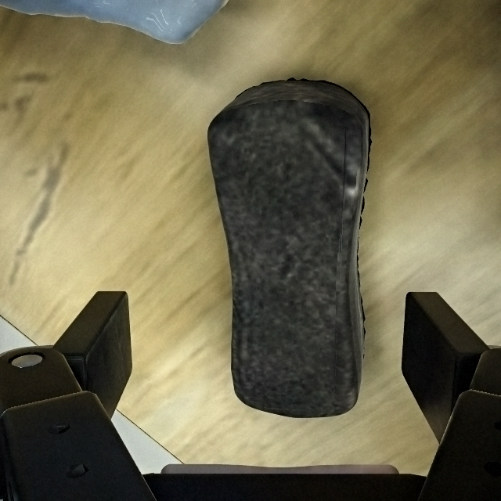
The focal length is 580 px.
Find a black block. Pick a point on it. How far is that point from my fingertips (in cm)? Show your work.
Where the fingertips would meet: at (265, 324), depth: about 14.5 cm
Black block: at (298, 290), depth: about 20.4 cm
Forward = object depth - fingertip depth = 20.4 - 14.5 = 5.9 cm
Right of the fingertips: about 1.3 cm
Down from the fingertips: about -0.5 cm
Straight-line distance = sqrt(forward^2 + right^2 + down^2) = sqrt(5.9^2 + 1.3^2 + (-0.5)^2) = 6.1 cm
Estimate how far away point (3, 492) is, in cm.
9.1
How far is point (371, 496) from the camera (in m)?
0.064
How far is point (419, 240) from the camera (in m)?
0.219
